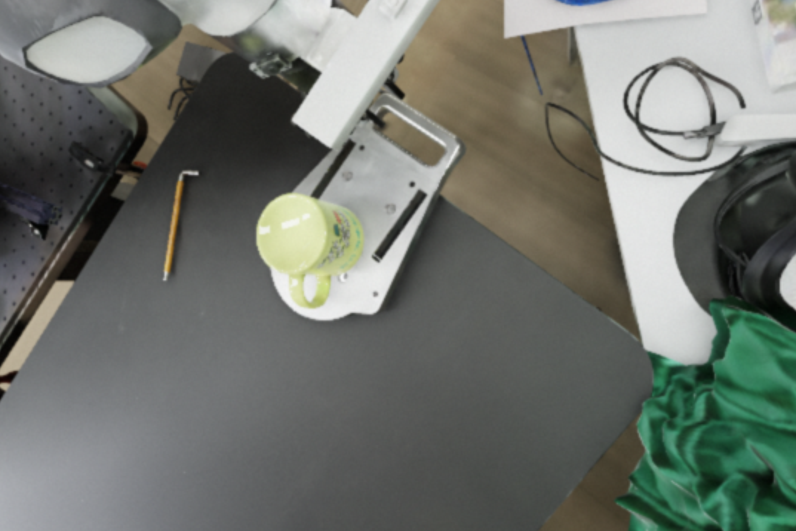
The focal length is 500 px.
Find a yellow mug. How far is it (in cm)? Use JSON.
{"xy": [295, 221], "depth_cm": 51.0}
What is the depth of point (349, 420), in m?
0.59
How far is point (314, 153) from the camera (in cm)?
64.2
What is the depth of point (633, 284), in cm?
52.2
